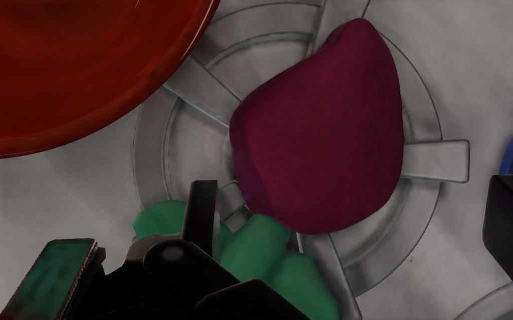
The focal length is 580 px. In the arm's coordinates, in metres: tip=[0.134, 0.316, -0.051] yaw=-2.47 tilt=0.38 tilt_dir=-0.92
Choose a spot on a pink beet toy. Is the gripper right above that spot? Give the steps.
Pink beet toy: pixel (320, 151)
Spot straight below the gripper: (332, 190)
Gap right in the image ≈ -0.004 m
Gap up in the image ≈ 0.013 m
Image right, in the arm's axes = (cos(yaw), sin(yaw)) = (cos(-2.47), sin(-2.47)) = (-0.783, -0.622)
Image up, in the arm's axes = (-sin(yaw), cos(yaw)) = (0.622, -0.783)
Move = gap right × image right + gap up × image up = -0.004 × (-0.783, -0.622) + 0.013 × (0.622, -0.783) = (0.011, -0.008) m
Goal = tip + move = (0.134, 0.316) + (0.011, -0.008) = (0.145, 0.308) m
Length of the move = √(0.011² + (-0.008)²) = 0.014 m
Lined up (within 0.02 m)? 0.014 < 0.02, so yes
